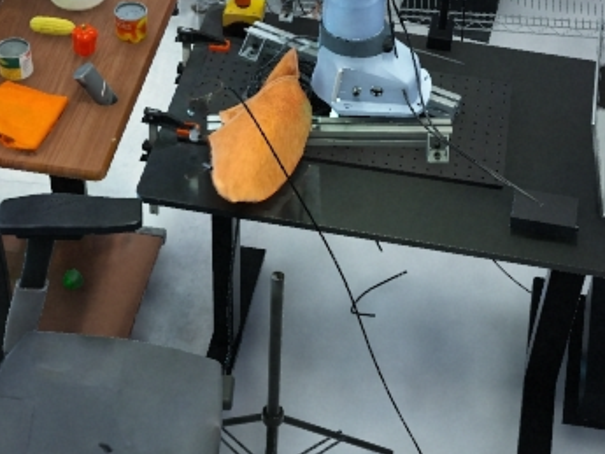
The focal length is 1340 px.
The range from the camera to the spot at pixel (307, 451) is 2.77m.
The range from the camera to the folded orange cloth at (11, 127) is 2.47m.
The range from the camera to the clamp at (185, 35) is 2.66m.
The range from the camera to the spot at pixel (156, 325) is 3.15m.
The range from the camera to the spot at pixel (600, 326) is 2.91m.
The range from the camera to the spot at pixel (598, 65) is 2.35m.
